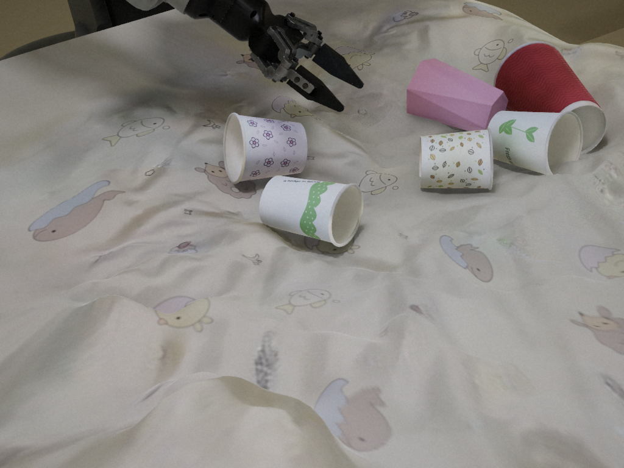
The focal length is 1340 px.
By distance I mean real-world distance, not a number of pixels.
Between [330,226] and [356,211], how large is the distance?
2.39 inches

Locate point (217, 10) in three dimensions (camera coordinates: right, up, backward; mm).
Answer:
(-94, 223, -1334)

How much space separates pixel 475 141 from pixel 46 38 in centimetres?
116.7

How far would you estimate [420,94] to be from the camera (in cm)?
148.5

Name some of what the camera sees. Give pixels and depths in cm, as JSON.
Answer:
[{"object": "pink faceted plastic cup", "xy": [456, 107], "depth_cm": 147.2}, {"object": "white paper cup", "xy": [291, 196], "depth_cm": 126.2}, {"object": "leaf-patterned paper cup", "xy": [457, 152], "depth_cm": 134.6}, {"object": "pale pink patterned paper cup", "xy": [274, 147], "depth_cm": 135.8}]

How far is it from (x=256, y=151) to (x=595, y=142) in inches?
14.95

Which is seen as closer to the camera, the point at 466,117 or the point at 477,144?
the point at 477,144

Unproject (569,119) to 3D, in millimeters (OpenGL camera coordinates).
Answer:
(270, 120, -1400)

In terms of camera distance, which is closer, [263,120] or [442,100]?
[263,120]

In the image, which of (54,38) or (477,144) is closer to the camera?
(477,144)

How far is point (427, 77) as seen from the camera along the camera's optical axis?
148.6 centimetres

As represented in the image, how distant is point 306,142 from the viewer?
137.4 centimetres

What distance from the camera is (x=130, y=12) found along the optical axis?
6.829ft

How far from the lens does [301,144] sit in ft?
4.500

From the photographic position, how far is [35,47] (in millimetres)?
2261

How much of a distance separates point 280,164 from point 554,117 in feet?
0.936

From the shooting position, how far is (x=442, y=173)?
1.350 metres

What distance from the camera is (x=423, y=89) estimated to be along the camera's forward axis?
58.39 inches
